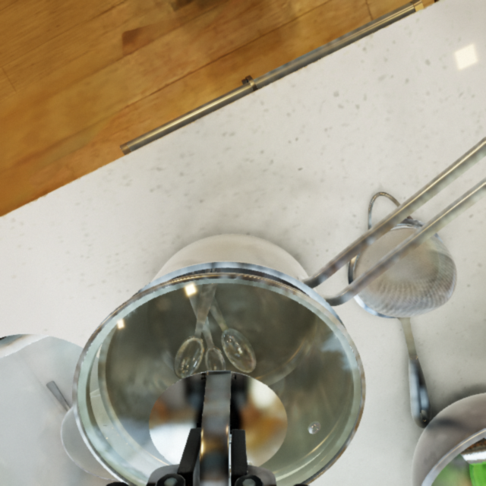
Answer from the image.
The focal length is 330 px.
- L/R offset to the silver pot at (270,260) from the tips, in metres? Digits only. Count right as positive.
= 0.032
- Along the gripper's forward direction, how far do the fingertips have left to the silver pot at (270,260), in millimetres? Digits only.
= 62
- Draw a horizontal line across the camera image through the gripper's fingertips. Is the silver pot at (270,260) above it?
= yes
